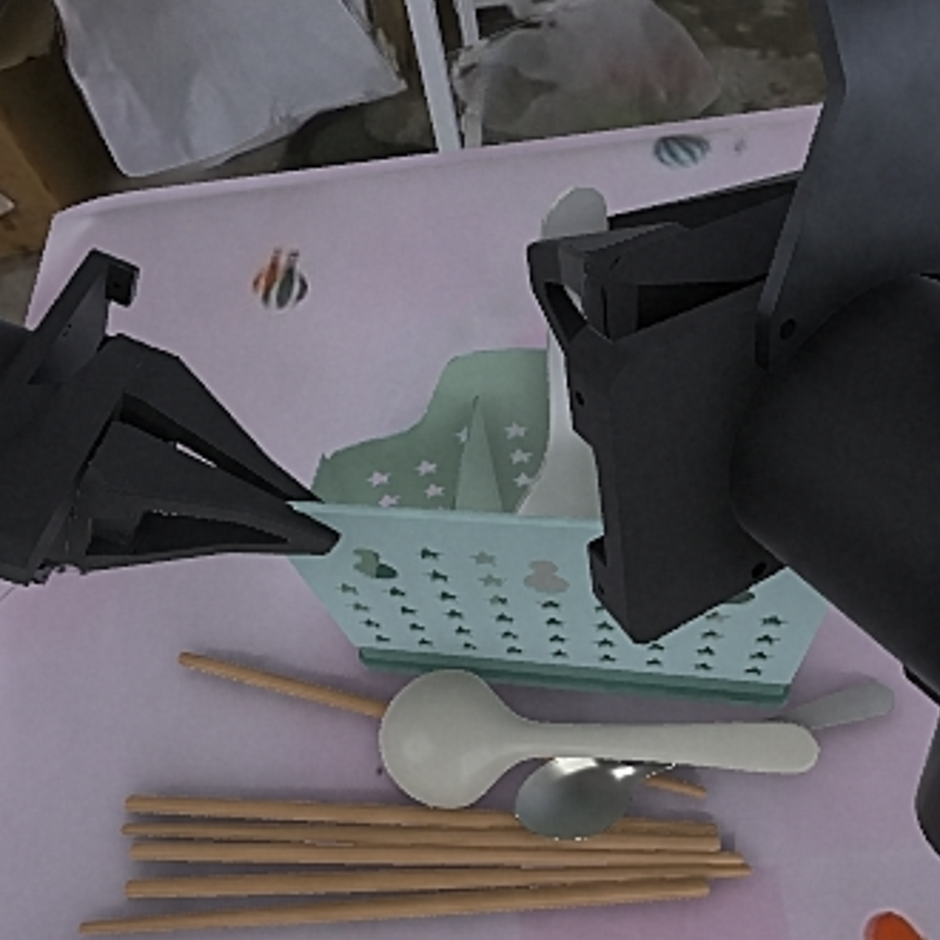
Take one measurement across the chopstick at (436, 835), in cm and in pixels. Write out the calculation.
Physical size ≈ 24.5 cm
Edges: (122, 828), (720, 842)
Size in the image = √((720 - 122)² + (842 - 828)²) = 598 px
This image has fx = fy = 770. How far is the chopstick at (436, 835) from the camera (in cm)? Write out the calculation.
Depth = focal length × physical size / size in the image = 770 × 24.5 / 598 = 31.5 cm
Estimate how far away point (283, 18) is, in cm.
136.7
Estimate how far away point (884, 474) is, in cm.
10.8
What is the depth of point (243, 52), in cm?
136.4
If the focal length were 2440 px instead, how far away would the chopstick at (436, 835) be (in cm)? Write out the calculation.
Depth = focal length × physical size / size in the image = 2440 × 24.5 / 598 = 100.0 cm
